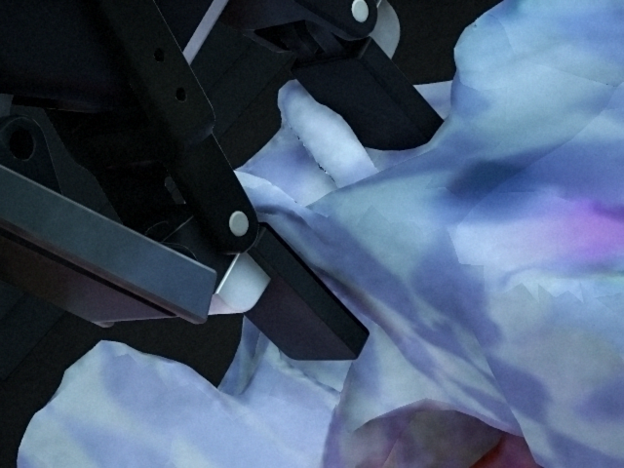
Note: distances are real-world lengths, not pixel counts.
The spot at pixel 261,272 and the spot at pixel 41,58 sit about 7 cm from each other.
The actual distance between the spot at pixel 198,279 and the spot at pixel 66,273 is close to 3 cm.
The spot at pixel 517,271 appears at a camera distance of 44 cm.
